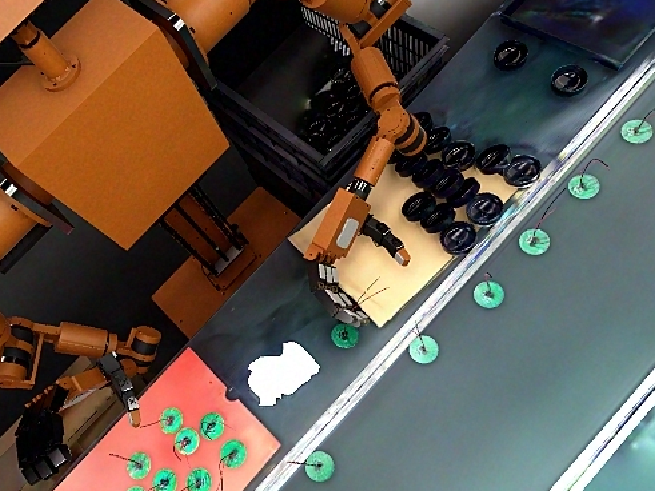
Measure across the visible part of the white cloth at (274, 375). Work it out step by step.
Real size: about 14.7 cm
Endpoints: (252, 389), (308, 355)
Size in pixels = sqrt((308 - 252)^2 + (389 - 355)^2) = 66 px
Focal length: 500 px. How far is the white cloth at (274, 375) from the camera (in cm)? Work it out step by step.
Distance from the camera = focal length * real size / size in pixels = 500 * 14.7 / 66 = 111.4 cm
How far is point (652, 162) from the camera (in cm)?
106.8
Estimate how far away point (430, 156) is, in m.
1.199
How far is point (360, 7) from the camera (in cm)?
100.7
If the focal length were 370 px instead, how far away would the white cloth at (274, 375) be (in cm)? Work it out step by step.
Distance from the camera = focal length * real size / size in pixels = 370 * 14.7 / 66 = 82.4 cm
